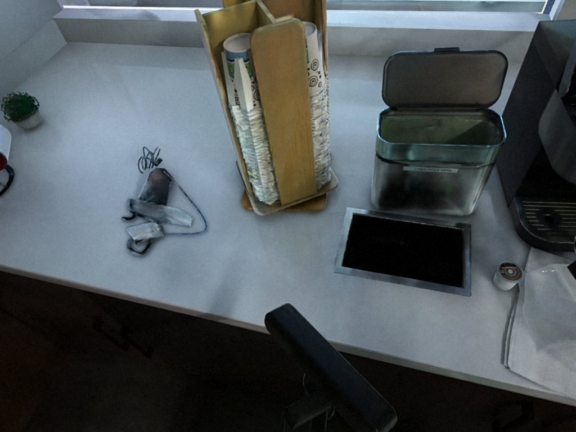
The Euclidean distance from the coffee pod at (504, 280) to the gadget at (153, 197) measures 83 centimeters.
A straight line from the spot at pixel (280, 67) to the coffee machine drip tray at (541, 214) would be 64 centimeters long.
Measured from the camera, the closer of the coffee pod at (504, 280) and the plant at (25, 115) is the coffee pod.
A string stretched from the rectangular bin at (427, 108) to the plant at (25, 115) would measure 124 centimeters.
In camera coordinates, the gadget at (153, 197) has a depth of 101 centimeters.
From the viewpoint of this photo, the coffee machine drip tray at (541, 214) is 83 centimeters away.
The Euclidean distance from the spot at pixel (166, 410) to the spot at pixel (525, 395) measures 131 centimeters.
